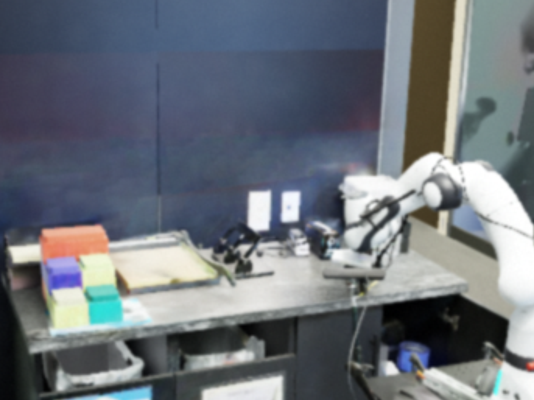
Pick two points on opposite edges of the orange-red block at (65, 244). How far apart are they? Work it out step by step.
True size ≈ 20.3 cm
Edge pixels: (40, 247), (108, 240)
Size in pixels = sqrt((108 - 40)^2 + (247 - 240)^2) = 68 px
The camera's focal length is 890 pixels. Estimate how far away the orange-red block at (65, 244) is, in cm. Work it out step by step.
Distance = focal length * true size / size in pixels = 890 * 20.3 / 68 = 265.7 cm
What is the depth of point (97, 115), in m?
2.992
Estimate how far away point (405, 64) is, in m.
3.410
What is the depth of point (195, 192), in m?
3.221
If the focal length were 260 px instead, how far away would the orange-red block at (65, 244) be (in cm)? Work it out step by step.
Distance = focal length * true size / size in pixels = 260 * 20.3 / 68 = 77.6 cm
